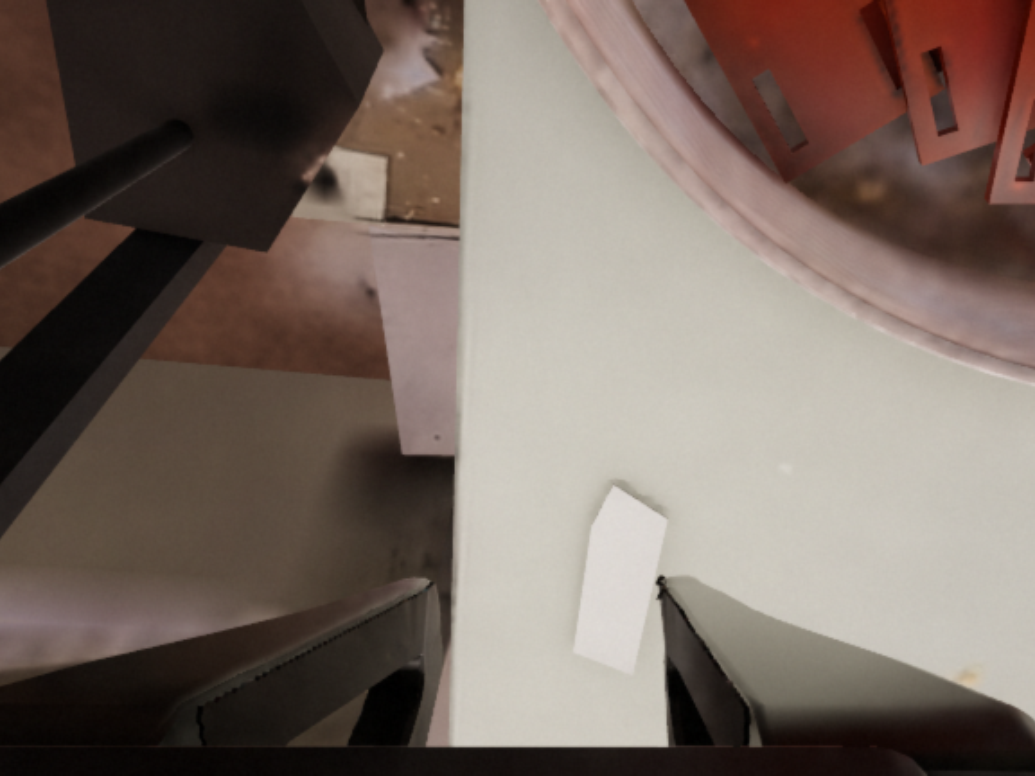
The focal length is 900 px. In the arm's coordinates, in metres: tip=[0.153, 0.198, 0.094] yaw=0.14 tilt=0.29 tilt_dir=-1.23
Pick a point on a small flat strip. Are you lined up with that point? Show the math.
Small flat strip: at (635, 527)
Where the gripper would land: (554, 395)
Error right in the image ≈ 0.017 m
Error up in the image ≈ -0.033 m
Image right, in the arm's axes = (cos(yaw), sin(yaw)) = (cos(0.14), sin(0.14)) = (0.990, 0.140)
Image up, in the arm's axes = (-sin(yaw), cos(yaw)) = (-0.140, 0.990)
Move = error right × image right + error up × image up = 0.017 × (0.990, 0.140) + (-0.033) × (-0.140, 0.990) = (0.021, -0.030) m
Goal = tip + move = (0.153, 0.198) + (0.021, -0.030) = (0.174, 0.168) m
Length of the move = √(0.021² + (-0.030)²) = 0.037 m
Lined up (within 0.02 m)? 0.037 ≥ 0.02, so no
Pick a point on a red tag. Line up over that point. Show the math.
Red tag: at (965, 61)
Where the gripper would land: (554, 395)
Error right in the image ≈ 0.063 m
Error up in the image ≈ 0.069 m
Image right, in the arm's axes = (cos(yaw), sin(yaw)) = (cos(0.14), sin(0.14)) = (0.990, 0.140)
Image up, in the arm's axes = (-sin(yaw), cos(yaw)) = (-0.140, 0.990)
Move = error right × image right + error up × image up = 0.063 × (0.990, 0.140) + 0.069 × (-0.140, 0.990) = (0.053, 0.077) m
Goal = tip + move = (0.153, 0.198) + (0.053, 0.077) = (0.206, 0.275) m
Length of the move = √(0.053² + 0.077²) = 0.093 m
Lined up already (within 0.02 m)? 0.093 ≥ 0.02, so no
